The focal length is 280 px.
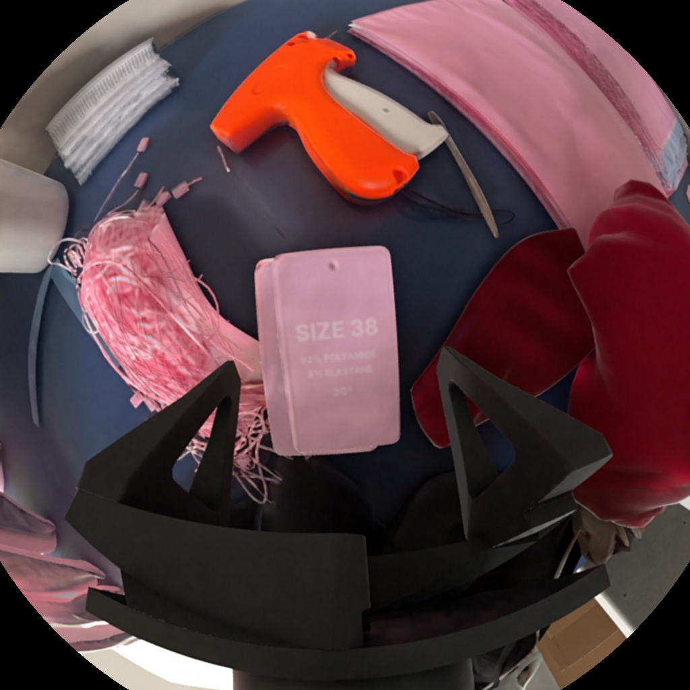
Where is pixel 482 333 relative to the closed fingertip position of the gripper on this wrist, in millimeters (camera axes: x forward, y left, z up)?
(16, -75, 14)

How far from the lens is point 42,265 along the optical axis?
0.117 m

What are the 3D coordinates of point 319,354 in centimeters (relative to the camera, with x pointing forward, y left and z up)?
(11.3, 1.0, -0.4)

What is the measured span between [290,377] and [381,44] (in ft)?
0.720

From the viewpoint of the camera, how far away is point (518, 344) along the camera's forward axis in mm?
135

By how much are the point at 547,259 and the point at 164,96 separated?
0.896 feet

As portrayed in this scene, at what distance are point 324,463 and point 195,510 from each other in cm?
8.3

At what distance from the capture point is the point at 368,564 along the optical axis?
0.222 feet

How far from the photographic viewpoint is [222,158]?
4.92 inches

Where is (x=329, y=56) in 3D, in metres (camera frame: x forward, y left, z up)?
(0.100, 0.009, 0.167)

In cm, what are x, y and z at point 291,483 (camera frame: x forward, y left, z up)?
(13.4, 2.8, -7.3)

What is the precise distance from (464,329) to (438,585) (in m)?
0.115

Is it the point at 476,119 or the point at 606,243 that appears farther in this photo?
the point at 476,119

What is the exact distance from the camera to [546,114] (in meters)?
0.116

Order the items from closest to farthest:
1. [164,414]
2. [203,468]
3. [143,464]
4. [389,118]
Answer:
[143,464] → [164,414] → [203,468] → [389,118]

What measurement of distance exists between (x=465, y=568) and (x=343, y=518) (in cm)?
8.1

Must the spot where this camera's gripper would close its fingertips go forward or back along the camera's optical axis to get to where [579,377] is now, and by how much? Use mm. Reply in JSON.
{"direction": "forward", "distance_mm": 26}

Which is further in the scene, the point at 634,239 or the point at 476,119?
the point at 476,119

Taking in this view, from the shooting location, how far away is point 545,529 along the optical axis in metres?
0.063

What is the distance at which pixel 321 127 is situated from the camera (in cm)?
10.9

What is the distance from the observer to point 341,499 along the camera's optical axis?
13.6cm

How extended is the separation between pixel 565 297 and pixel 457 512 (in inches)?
5.70

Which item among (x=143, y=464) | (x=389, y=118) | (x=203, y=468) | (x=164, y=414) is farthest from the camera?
(x=389, y=118)

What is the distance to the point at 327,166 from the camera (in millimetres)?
114

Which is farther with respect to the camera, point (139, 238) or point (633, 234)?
point (139, 238)

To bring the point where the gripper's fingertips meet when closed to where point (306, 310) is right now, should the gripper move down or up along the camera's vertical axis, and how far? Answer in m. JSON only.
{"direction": "up", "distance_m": 0.022}

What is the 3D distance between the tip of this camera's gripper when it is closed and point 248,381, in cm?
4.8
